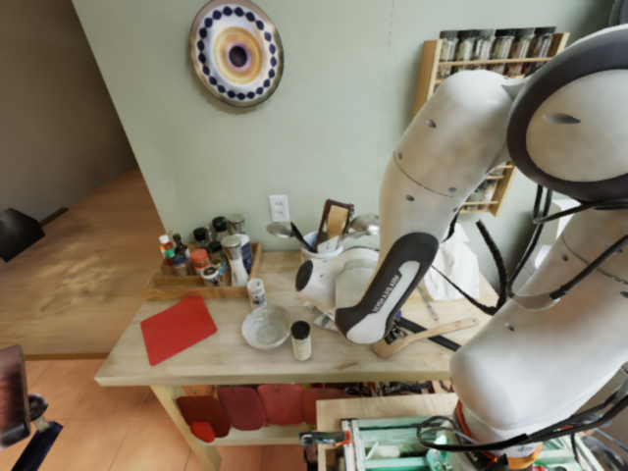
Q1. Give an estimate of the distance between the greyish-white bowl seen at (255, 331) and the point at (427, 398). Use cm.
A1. 49.5 cm.

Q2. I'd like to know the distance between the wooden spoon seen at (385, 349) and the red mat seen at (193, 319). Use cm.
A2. 59.0 cm.

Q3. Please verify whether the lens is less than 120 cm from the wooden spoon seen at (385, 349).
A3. Yes.

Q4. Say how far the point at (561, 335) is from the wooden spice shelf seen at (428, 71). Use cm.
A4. 71.0 cm.

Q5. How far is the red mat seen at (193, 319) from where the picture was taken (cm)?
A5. 87.1 cm.

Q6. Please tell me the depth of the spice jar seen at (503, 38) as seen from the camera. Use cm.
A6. 69.6 cm.

